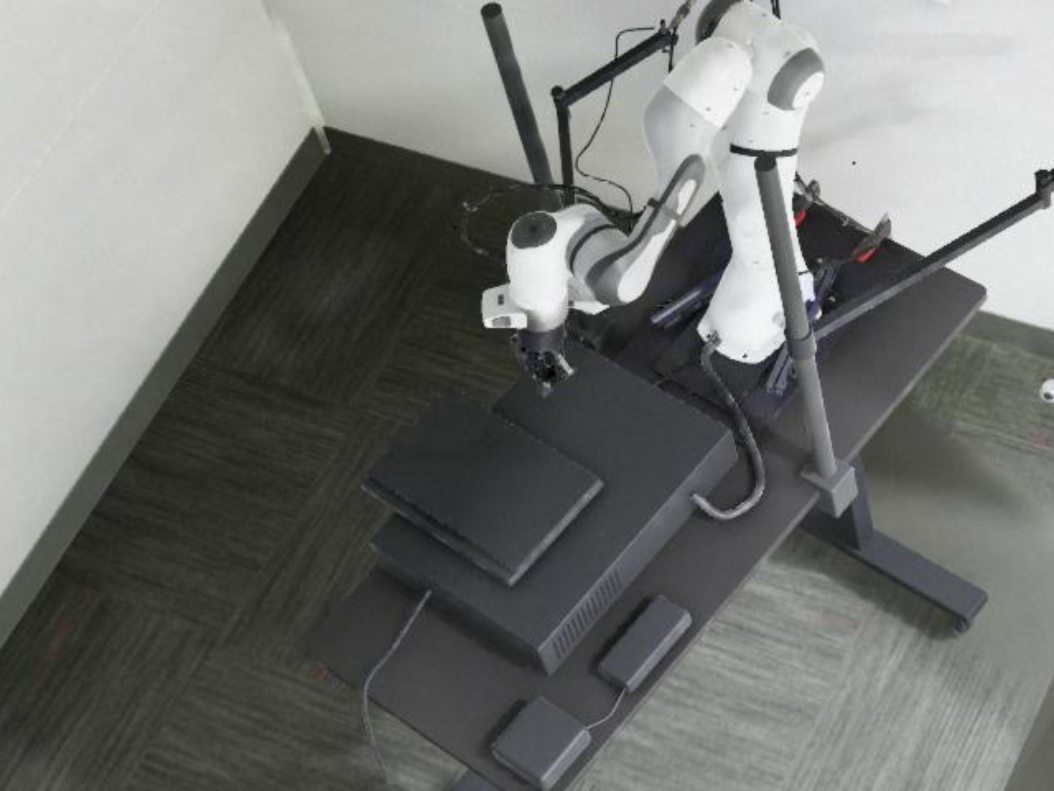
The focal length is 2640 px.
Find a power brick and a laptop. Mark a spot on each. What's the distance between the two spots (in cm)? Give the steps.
Power brick: pixel (618, 668), depth ≈ 417.4 cm
Laptop: pixel (470, 455), depth ≈ 437.0 cm
Difference in the image plane ≈ 40.7 cm
Depth difference = 437.0 - 417.4 = 19.6 cm
Straight-line distance = √(difference in the image plane² + depth difference²) = √(40.7² + 19.6²) = 45.2 cm
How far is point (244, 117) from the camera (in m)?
5.84
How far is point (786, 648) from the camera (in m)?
5.19
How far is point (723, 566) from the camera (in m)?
4.28
